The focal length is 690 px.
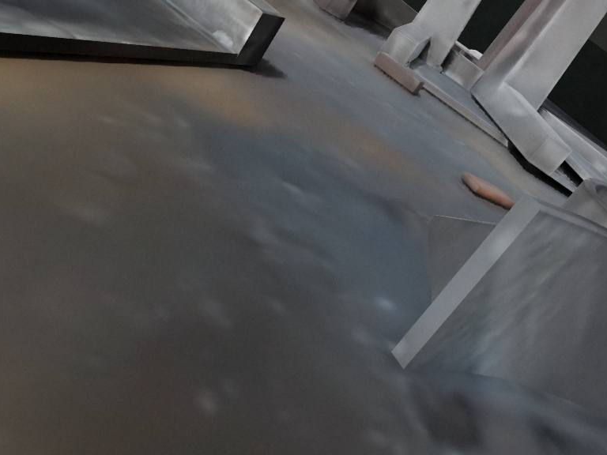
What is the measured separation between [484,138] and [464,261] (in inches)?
9.50

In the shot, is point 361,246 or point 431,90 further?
point 431,90

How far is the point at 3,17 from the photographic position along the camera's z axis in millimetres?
122

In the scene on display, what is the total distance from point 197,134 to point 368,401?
6.9cm

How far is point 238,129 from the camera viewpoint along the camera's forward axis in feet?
0.518

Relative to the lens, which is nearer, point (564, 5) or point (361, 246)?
point (361, 246)

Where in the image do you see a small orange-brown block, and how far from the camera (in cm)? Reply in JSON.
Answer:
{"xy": [488, 189], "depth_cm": 24.4}

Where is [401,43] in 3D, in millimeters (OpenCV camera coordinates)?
(53, -100, 375)

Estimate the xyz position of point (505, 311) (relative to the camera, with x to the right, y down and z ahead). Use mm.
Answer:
(33, 14, 114)

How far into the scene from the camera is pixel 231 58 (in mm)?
193

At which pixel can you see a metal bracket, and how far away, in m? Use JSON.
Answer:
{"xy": [556, 20], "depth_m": 0.398}

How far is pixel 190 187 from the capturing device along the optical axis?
0.393 ft

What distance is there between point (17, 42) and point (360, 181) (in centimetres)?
8.8

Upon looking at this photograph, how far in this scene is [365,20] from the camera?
0.495m

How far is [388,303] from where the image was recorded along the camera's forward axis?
0.418 ft

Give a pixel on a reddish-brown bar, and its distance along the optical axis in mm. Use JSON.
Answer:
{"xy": [389, 69], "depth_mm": 344}

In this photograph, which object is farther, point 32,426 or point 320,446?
point 320,446

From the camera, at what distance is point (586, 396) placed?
0.139 metres

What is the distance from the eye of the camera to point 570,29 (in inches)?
15.80

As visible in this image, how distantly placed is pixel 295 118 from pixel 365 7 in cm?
35.0
